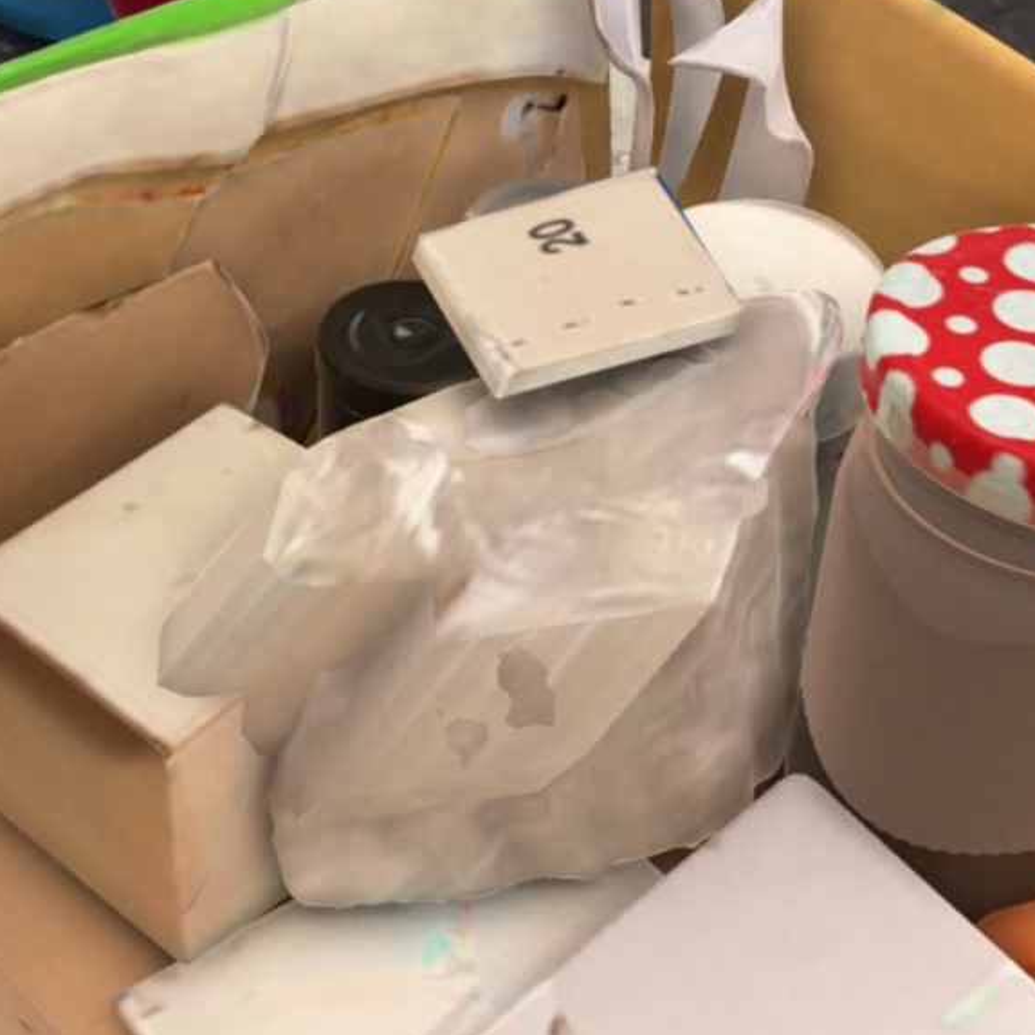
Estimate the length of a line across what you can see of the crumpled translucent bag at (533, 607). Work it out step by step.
True size ≈ 7.6 cm
Opposite edges: (466, 382), (610, 865)
Apparent size = sqrt((610 - 466)^2 + (865 - 382)^2) = 504 px
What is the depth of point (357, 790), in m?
0.263
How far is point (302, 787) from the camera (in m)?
0.265
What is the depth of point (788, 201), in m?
0.333
